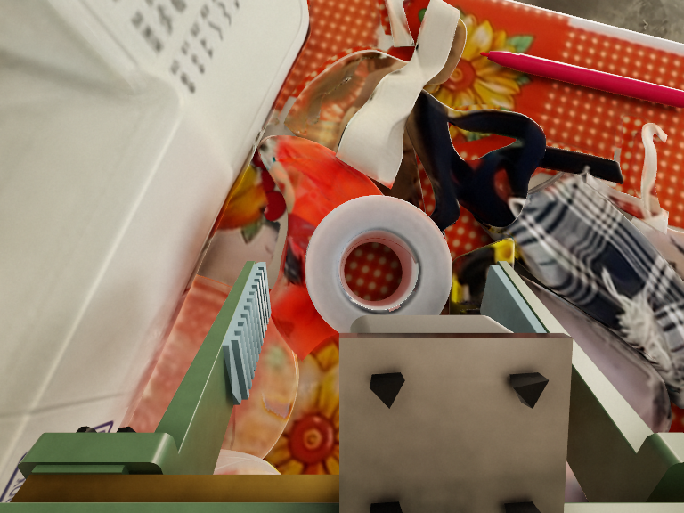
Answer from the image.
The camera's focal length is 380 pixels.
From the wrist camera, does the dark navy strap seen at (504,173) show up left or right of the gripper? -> right
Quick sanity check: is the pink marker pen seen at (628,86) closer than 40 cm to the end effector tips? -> yep
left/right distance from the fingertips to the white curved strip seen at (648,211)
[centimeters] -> right by 15.7 cm
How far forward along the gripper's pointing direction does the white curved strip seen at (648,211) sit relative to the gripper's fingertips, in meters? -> ~0.072 m
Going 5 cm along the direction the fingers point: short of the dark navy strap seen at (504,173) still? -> yep
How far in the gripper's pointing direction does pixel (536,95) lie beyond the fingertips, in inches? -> ~5.2 in
